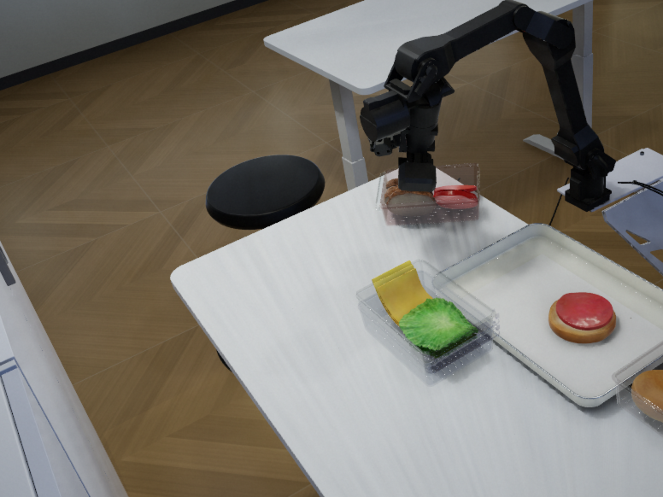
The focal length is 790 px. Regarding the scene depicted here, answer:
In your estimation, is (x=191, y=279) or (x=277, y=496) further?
(x=277, y=496)

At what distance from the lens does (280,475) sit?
6.980 feet

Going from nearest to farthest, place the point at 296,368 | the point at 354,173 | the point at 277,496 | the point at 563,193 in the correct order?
the point at 296,368, the point at 563,193, the point at 277,496, the point at 354,173

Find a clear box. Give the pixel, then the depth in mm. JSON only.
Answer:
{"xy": [475, 317], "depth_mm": 1210}

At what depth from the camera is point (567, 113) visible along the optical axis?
138.7 cm

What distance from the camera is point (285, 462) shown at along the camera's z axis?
2160 mm

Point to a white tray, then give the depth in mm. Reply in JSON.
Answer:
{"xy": [631, 291], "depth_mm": 1254}

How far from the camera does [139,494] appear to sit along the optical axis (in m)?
2.159

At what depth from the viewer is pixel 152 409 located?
2.416m

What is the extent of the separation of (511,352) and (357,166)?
1393 mm

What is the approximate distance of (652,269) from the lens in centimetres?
254.4

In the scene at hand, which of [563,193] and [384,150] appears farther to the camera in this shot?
[563,193]

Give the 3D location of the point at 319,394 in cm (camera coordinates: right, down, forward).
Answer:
(-1.9, 22.1, 119.1)

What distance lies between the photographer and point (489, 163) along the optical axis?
3.250 meters

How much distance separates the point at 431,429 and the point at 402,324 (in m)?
0.182

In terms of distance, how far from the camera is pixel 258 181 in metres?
2.305

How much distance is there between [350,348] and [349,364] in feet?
0.114

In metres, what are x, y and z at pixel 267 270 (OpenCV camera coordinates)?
(-0.119, 0.041, 1.474)

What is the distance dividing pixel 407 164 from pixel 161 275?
1873 mm

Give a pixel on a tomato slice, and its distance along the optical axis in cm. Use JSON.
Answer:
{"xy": [601, 311], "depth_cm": 119.0}
